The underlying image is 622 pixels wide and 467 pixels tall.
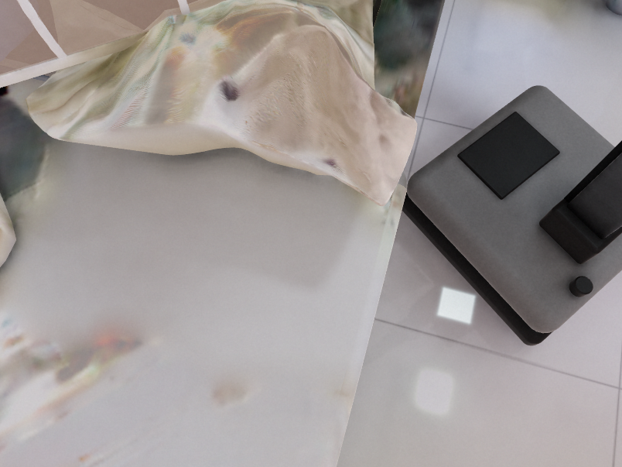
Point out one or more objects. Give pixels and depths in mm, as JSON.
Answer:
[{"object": "beige rag", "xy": [203, 69], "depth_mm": 302}]

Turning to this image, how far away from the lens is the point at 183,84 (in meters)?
0.305

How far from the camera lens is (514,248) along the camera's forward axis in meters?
1.101

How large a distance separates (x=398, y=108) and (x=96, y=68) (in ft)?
0.669

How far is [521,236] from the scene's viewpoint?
3.642 feet

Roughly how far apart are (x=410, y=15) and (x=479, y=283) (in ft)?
2.904

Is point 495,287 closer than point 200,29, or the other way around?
point 200,29

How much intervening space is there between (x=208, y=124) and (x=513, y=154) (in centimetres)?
103.6

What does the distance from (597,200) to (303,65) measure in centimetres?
86.1

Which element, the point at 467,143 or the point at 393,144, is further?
the point at 467,143

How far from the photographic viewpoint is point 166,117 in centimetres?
30.9

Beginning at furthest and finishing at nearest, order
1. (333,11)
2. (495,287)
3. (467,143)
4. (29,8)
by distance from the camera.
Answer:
(467,143) → (495,287) → (333,11) → (29,8)

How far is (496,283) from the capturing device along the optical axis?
1.108m

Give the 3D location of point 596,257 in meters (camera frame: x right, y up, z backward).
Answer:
(0.631, -0.053, -1.085)

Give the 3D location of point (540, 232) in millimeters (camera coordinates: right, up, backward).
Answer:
(516, 2, -1111)

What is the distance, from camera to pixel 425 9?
40.3cm

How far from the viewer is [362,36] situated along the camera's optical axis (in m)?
0.371

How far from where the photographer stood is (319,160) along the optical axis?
0.298m
